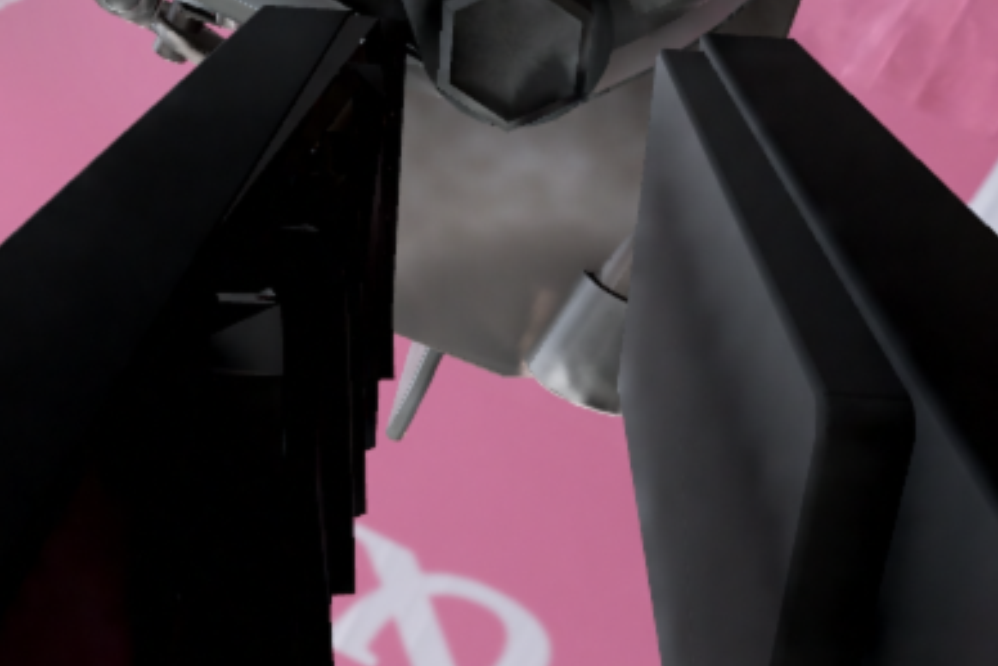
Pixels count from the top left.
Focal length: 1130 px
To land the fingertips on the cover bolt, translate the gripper 3 millimetres to the left, 10 millimetres up and 6 millimetres forward.
